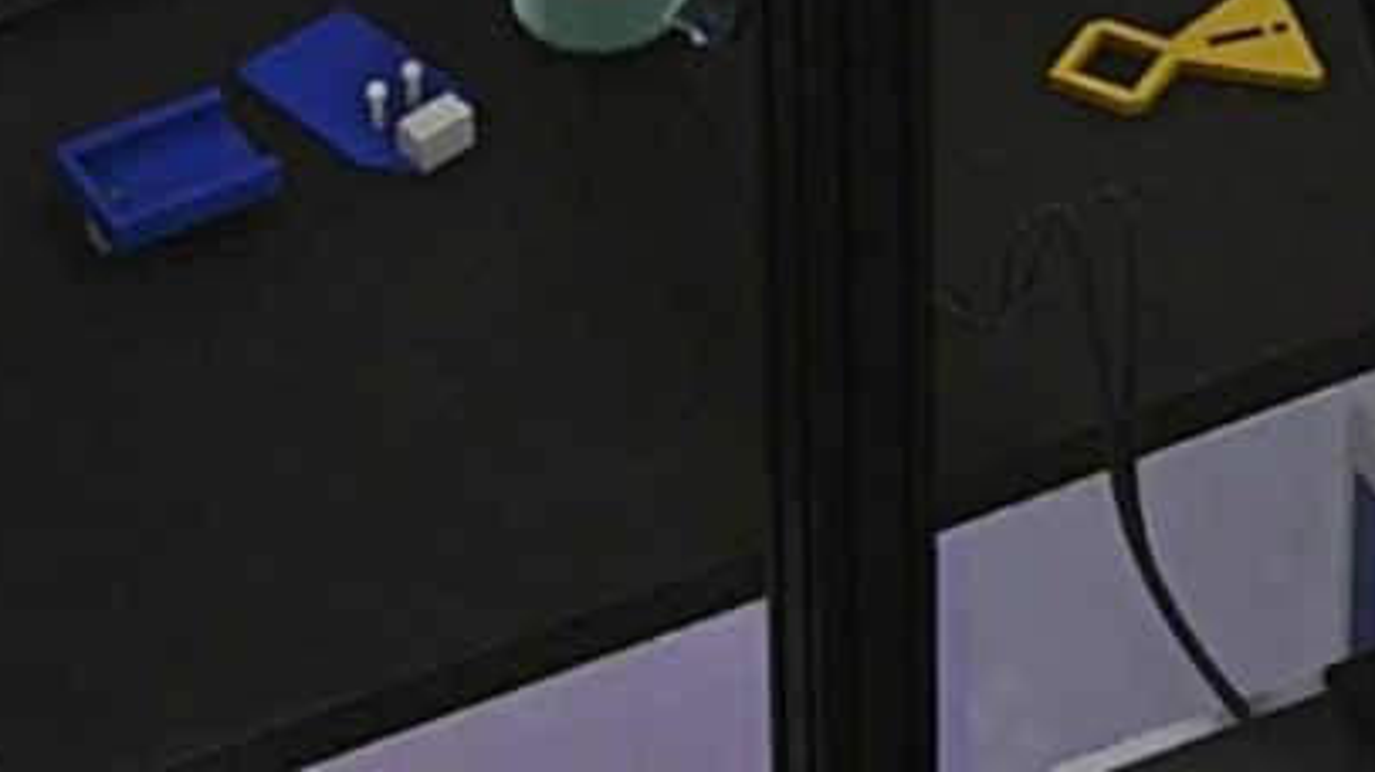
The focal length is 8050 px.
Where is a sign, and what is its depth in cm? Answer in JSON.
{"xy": [1247, 22], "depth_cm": 304.9}
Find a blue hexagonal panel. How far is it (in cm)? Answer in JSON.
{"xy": [408, 99], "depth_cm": 303.5}
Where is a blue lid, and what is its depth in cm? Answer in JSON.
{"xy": [130, 160], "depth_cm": 299.3}
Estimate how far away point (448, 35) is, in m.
3.08
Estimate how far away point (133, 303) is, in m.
2.96
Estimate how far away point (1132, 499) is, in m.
2.77
